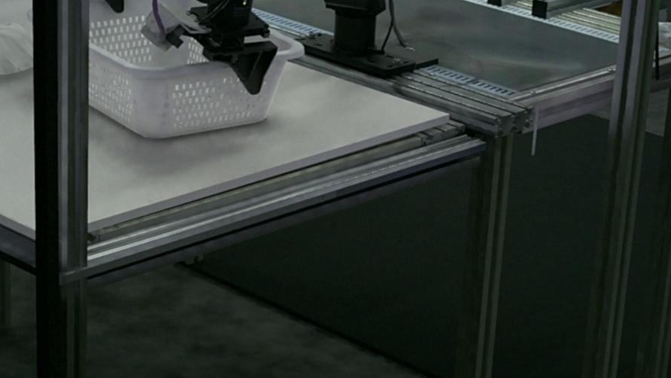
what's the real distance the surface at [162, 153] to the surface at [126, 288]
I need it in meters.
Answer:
1.51 m
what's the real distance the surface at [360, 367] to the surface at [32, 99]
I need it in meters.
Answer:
1.19 m
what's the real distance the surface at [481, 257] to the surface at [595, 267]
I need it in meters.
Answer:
0.26 m
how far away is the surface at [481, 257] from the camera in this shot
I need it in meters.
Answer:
2.67 m
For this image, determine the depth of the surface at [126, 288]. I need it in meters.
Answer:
3.84 m
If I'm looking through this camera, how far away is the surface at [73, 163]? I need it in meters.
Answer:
2.03 m
